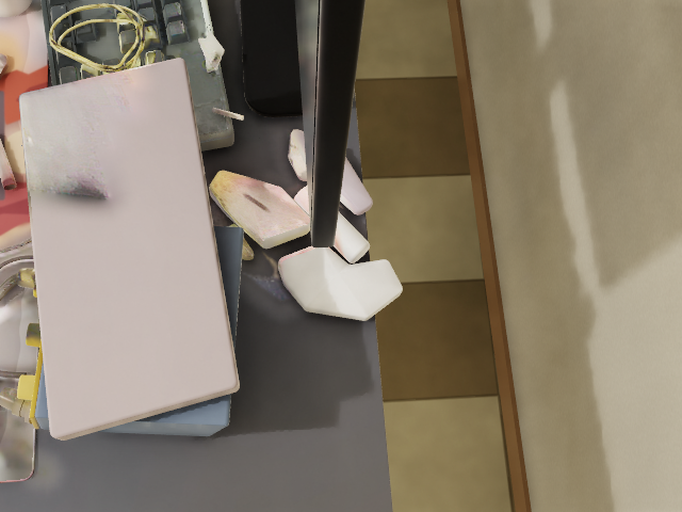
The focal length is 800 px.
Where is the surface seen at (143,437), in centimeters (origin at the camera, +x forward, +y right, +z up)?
(64.9, -16.0, -14.7)

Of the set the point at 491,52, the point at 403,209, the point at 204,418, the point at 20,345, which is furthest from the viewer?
the point at 403,209

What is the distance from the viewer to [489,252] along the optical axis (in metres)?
1.440

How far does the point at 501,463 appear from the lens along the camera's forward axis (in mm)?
1390

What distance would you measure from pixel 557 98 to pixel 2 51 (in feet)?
2.252

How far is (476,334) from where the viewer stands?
1.457 m

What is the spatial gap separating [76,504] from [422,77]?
1.188 metres

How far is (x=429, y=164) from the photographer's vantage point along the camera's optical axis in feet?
5.101

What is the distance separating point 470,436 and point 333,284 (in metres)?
0.822

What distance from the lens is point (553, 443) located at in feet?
3.835

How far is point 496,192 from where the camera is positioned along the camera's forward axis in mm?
1404

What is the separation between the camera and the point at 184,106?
615 millimetres

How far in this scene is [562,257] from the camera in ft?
3.567

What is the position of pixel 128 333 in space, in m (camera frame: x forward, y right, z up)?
(0.560, -0.149, -0.054)

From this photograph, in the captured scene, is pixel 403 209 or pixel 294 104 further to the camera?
pixel 403 209

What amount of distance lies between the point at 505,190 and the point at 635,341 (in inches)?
20.32

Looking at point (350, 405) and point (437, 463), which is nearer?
point (350, 405)

